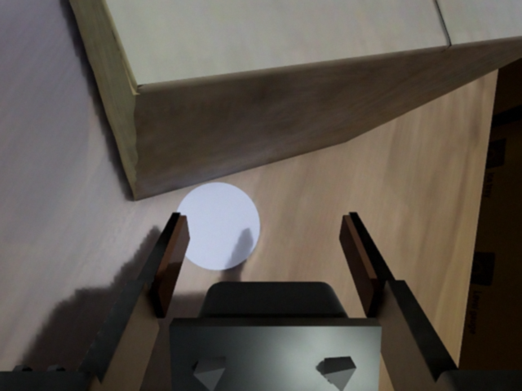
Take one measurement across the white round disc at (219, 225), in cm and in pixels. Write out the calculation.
Real span: about 7.7 cm
Edge pixels: (211, 182), (228, 268)
Apparent span = sqrt((228 - 211)^2 + (268 - 182)^2) = 88 px
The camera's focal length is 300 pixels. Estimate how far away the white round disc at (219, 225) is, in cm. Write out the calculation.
Distance = focal length * real span / apparent span = 300 * 7.7 / 88 = 26.2 cm
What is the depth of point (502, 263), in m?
0.487
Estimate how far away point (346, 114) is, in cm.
17.1
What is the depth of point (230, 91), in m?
0.083
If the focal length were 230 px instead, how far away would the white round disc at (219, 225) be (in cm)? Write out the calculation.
Distance = focal length * real span / apparent span = 230 * 7.7 / 88 = 20.1 cm
